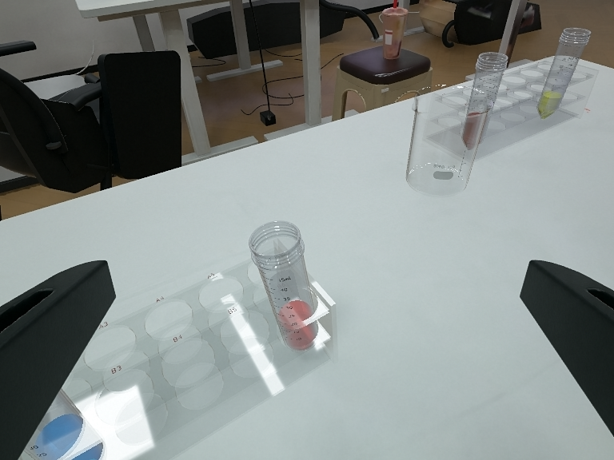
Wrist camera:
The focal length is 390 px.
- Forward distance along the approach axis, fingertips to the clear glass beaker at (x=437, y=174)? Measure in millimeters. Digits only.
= 325
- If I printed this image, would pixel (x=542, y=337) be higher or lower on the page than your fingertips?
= lower
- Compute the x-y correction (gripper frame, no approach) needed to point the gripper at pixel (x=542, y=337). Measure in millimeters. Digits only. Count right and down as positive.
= [179, 156]
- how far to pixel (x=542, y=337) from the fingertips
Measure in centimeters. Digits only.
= 28.7
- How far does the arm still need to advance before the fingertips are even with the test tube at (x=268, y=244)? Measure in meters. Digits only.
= 0.137
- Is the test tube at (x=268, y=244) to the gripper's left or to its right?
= left
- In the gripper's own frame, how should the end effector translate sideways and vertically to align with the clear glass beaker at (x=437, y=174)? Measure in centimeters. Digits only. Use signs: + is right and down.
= [13.6, 7.8]
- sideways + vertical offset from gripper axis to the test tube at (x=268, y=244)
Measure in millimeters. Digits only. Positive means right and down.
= [-26, 63]
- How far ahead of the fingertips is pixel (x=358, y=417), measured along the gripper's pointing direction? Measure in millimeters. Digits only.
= 107
